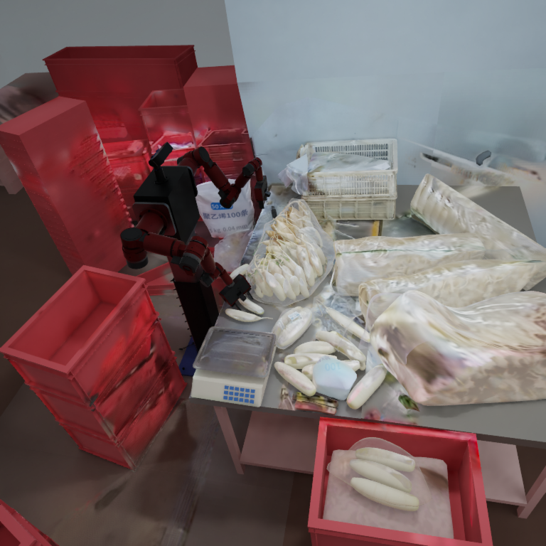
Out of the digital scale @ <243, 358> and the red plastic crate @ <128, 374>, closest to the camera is the digital scale.
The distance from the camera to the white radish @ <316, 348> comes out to 7 ft.
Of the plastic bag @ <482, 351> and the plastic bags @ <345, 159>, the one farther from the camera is the plastic bags.
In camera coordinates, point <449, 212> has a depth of 8 ft.
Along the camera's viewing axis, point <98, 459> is 9 ft out.
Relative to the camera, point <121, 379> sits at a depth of 8 ft.
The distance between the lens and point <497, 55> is 8 ft.
